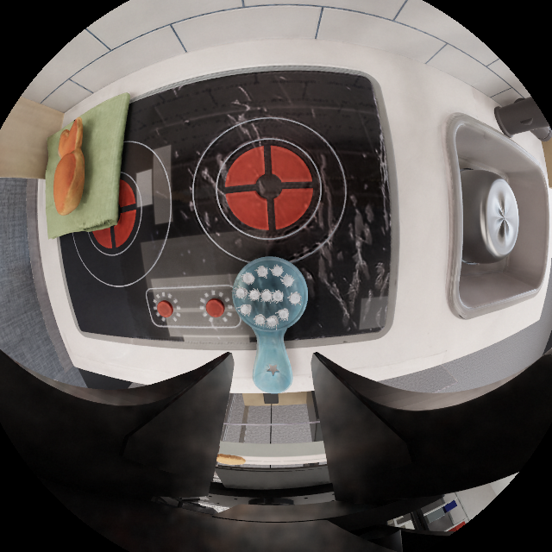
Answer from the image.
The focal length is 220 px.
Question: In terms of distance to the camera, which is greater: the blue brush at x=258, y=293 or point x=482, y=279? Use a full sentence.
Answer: As for the blue brush at x=258, y=293 and point x=482, y=279, the farther away is point x=482, y=279.

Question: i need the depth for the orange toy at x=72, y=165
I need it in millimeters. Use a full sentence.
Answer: In camera coordinates, the orange toy at x=72, y=165 has a depth of 86 millimetres.

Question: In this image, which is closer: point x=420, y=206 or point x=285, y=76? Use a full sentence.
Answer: Of the two, point x=420, y=206 and point x=285, y=76, the one nearest the camera is point x=285, y=76.

